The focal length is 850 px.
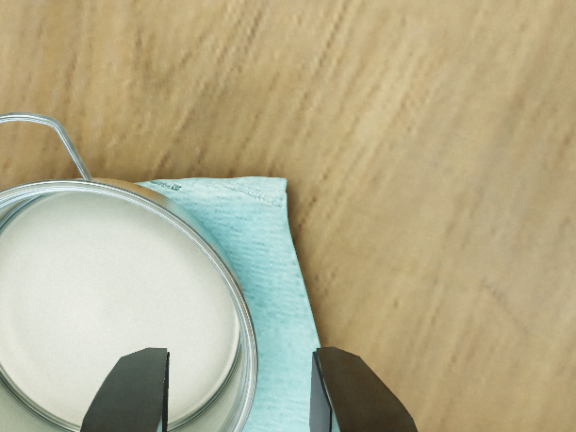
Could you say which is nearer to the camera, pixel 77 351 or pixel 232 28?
pixel 232 28

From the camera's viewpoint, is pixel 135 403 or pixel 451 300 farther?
pixel 451 300

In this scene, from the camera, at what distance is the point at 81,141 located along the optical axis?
254mm

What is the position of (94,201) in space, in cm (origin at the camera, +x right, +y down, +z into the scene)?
(-5.7, -0.4, 25.0)

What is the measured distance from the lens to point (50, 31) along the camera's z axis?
246 mm

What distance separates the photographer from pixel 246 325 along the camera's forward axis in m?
0.23

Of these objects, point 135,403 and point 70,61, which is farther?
point 70,61

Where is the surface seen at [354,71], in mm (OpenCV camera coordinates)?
(19, -41, 242)

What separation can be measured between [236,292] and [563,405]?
11.1 cm

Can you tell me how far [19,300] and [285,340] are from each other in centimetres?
8.4

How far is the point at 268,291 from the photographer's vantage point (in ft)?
0.83

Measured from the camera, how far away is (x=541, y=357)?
26.1cm

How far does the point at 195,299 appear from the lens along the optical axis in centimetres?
25.6

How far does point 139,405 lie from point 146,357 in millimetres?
25

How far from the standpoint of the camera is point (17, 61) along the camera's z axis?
249 mm

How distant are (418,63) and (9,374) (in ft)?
0.52

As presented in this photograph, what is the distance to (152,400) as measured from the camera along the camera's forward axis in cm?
18.5
